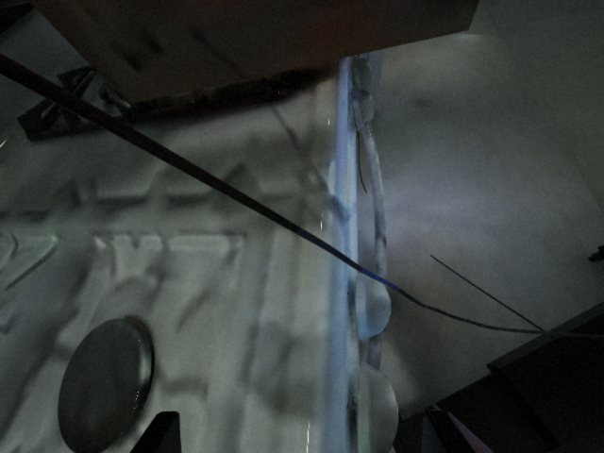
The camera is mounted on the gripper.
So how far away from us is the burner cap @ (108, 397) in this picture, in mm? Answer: 145mm
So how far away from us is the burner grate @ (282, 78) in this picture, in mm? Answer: 244mm
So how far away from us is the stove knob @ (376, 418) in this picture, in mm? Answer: 153mm
